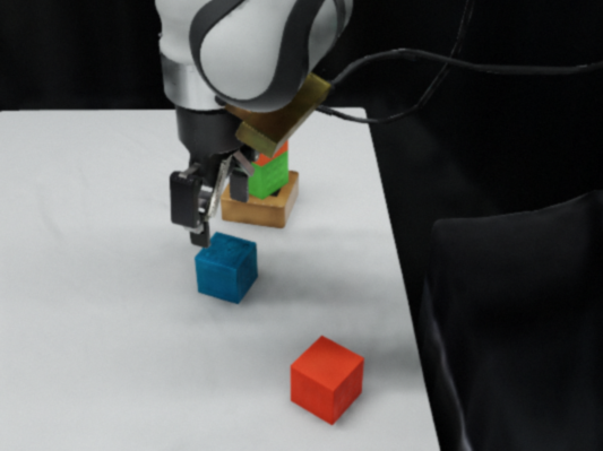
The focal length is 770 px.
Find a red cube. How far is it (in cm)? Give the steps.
Location: (327, 380)
Edge pixels: (307, 410), (344, 348)
Apparent size = √((344 - 307)² + (410 - 348)²) = 72 px
True size ≈ 7.3 cm
Depth = focal length × true size / apparent size = 770 × 7.3 / 72 = 78.1 cm
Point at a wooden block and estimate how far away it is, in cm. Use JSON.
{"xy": [263, 210], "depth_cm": 101.2}
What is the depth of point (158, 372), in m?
0.821
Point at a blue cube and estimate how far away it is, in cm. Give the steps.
Location: (225, 259)
Edge pixels: (217, 298), (235, 236)
Apparent size = √((235 - 217)² + (298 - 236)²) = 65 px
True size ≈ 7.6 cm
Depth = focal length × true size / apparent size = 770 × 7.6 / 65 = 90.0 cm
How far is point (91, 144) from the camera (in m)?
1.171
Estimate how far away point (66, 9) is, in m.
1.343
